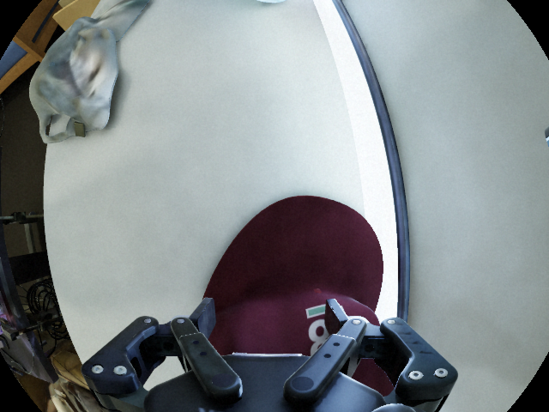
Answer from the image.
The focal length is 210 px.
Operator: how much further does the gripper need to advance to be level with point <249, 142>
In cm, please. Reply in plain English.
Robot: The gripper's remaining advance to be level with point <249, 142> is 2.9 cm.
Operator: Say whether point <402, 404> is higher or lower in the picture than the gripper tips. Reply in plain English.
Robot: Point <402, 404> is lower in the picture.
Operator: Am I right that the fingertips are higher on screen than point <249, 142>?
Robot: No.
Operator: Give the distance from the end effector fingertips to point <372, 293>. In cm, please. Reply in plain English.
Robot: Point <372, 293> sits 10.8 cm from the gripper's fingertips.
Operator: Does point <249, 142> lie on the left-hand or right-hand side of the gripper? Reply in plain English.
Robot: The side of the gripper that point <249, 142> is on is the left.
